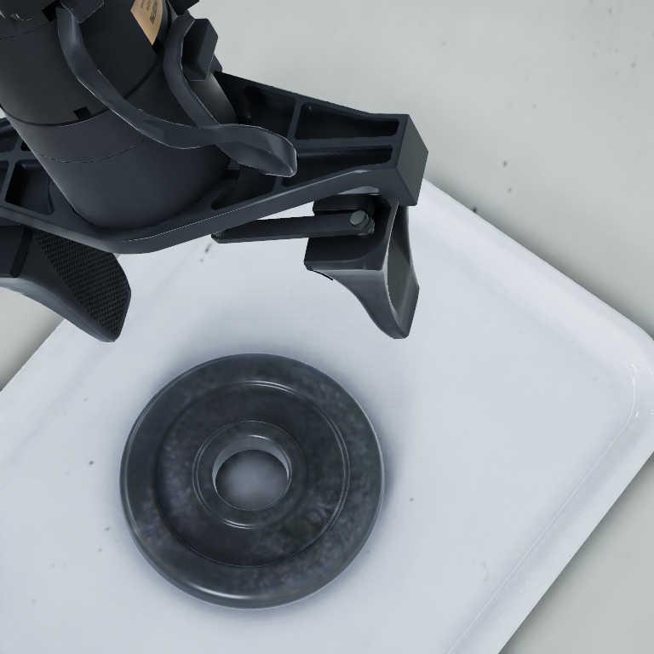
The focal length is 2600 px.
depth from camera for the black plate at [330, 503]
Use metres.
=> 0.91 metres.
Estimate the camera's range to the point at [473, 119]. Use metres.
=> 0.98 metres.
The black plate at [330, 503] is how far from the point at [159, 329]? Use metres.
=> 0.10 metres.
